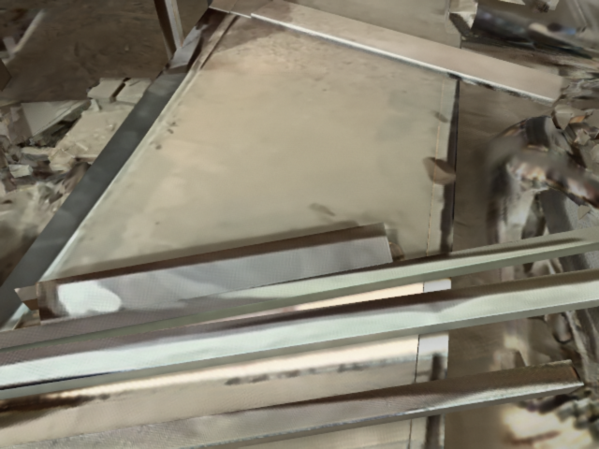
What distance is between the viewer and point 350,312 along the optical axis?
581 millimetres

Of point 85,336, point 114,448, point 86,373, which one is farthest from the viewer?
point 85,336

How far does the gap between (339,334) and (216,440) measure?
0.619 feet

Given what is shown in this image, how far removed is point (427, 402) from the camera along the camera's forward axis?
20.18 inches

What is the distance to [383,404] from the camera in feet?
1.670

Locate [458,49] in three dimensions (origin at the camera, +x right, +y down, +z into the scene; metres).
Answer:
(0.363, -0.402, 1.008)

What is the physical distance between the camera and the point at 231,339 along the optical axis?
1.809 ft

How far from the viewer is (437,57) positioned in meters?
0.984

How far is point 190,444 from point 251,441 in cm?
6.6

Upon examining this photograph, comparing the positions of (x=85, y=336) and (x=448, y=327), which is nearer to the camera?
(x=85, y=336)

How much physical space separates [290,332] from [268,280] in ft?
0.269

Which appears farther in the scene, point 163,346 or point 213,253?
point 213,253

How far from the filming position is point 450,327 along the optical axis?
0.602 metres

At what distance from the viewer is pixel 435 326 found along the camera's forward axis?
0.587m

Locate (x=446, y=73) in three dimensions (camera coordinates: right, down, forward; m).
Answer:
(0.323, -0.331, 0.963)

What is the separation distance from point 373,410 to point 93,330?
0.357 metres

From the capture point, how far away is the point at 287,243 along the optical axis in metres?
0.615
